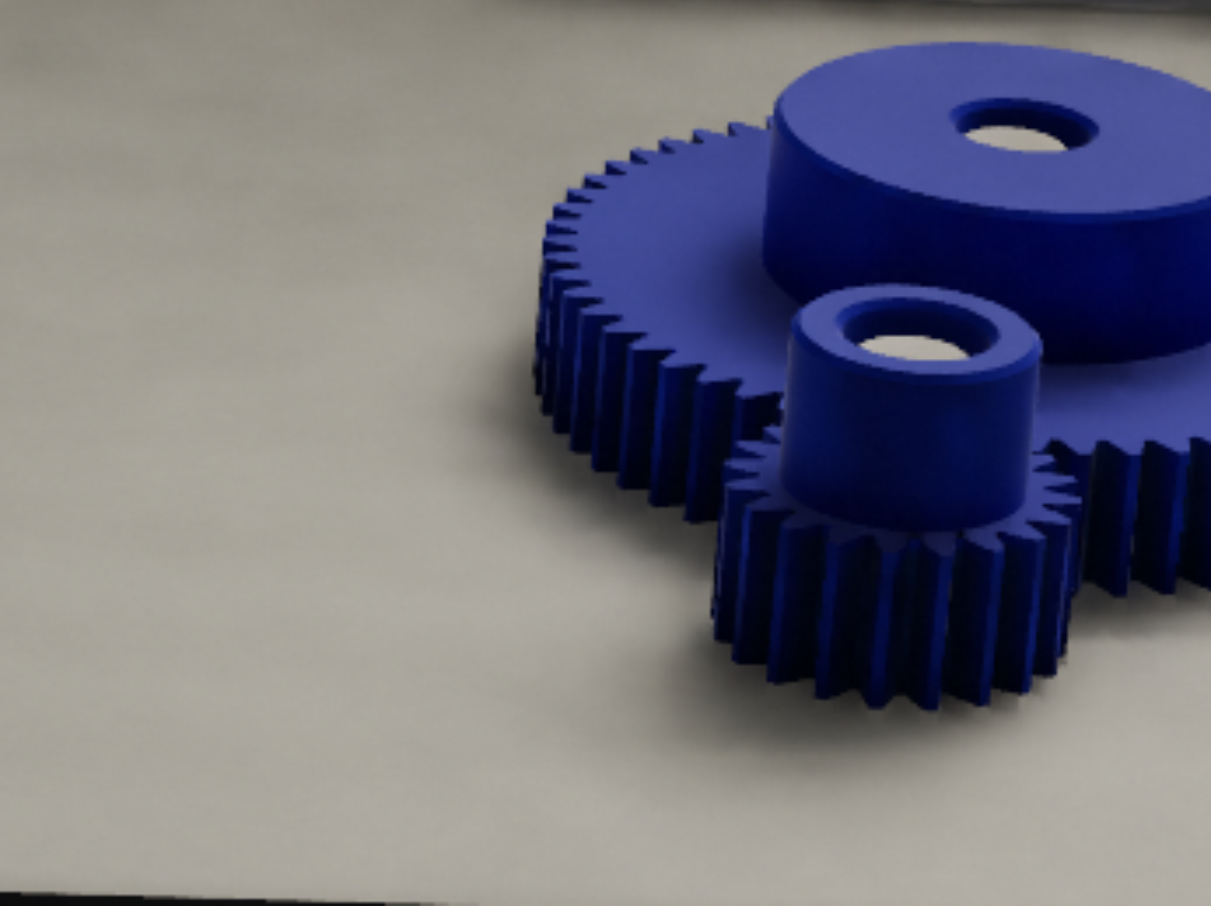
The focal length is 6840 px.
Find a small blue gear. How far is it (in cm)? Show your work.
Location: (911, 596)
Edges: (883, 706), (918, 287)
Size in pixels = sqrt((918 - 883)**2 + (706 - 287)**2) = 420 px
Real size ~ 2.7 cm
Depth = focal length * real size / size in pixels = 6840 * 2.7 / 420 = 44.0 cm
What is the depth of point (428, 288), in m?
0.473
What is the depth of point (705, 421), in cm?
43.6
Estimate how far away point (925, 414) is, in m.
0.412
